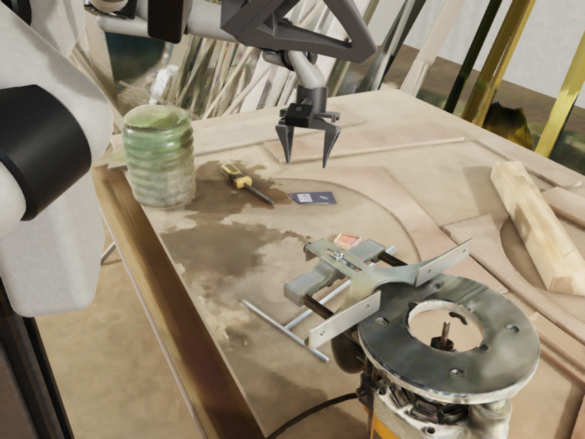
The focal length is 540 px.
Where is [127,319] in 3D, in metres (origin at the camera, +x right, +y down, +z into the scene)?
(-0.620, 0.375, 2.030)

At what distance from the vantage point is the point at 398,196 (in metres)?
1.21

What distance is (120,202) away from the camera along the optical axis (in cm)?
127.2

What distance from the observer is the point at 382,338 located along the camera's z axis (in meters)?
0.48

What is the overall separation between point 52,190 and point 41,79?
79 mm

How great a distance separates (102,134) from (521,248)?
0.87m

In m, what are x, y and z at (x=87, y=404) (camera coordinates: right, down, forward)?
(-0.641, 0.580, 1.691)

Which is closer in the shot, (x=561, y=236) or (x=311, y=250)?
(x=311, y=250)

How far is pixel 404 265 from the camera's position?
59.2 centimetres

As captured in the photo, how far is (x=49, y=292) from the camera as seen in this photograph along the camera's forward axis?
61.0cm

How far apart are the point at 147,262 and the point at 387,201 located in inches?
20.80

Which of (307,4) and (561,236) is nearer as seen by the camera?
(561,236)

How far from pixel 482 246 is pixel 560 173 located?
1.447ft

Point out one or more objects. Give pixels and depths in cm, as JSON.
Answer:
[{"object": "brown plywood strip", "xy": [394, 133], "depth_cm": 151.9}, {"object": "green ribbed container", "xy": [167, 136], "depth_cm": 109.5}, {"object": "brown curved wooden offcut", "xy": [355, 178], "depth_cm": 128.9}, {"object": "pale wooden block", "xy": [521, 203], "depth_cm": 110.0}]

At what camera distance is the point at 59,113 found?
1.240 feet

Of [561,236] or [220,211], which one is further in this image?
[220,211]

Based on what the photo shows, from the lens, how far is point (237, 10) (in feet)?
0.94

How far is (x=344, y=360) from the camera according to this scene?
1.983 ft
